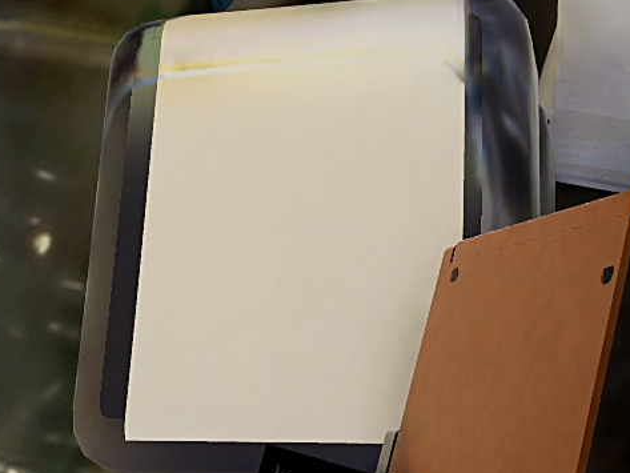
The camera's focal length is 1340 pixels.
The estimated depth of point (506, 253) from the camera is 330 mm.
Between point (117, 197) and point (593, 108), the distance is 185 mm.
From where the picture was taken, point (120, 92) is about 467 mm away.
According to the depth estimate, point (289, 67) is 451 mm from the camera.
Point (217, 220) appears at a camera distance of 439 mm.
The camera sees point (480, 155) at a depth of 425 mm.
